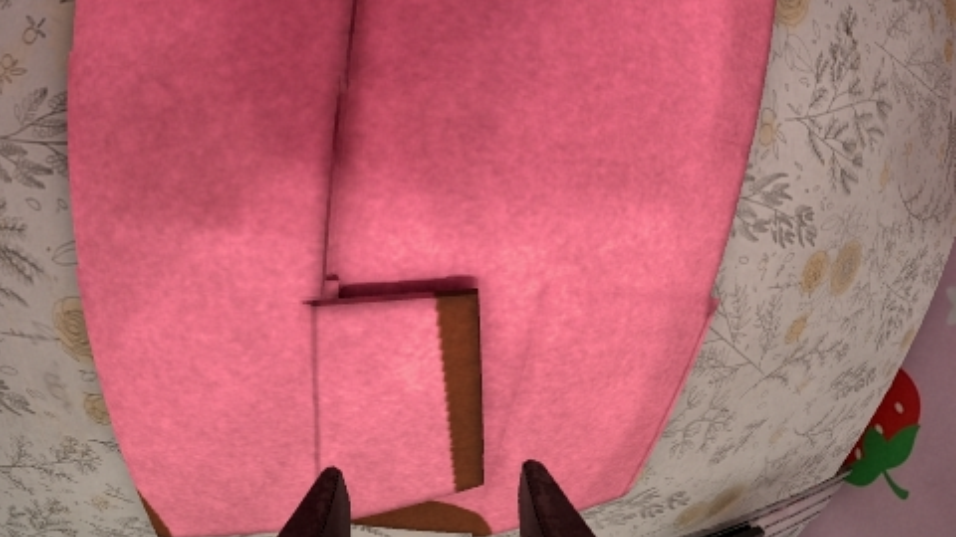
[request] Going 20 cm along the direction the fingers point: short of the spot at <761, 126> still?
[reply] No.
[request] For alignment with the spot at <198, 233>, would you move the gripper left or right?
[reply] left
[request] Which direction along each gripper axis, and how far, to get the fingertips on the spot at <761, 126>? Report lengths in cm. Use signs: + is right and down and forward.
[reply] (14.6, -5.9, 11.7)
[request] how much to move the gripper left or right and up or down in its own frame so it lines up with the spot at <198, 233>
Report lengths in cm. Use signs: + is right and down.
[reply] (-7.2, -3.2)
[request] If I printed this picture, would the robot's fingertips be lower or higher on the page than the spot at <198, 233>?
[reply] Lower.
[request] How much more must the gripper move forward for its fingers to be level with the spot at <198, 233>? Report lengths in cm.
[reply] 6.4
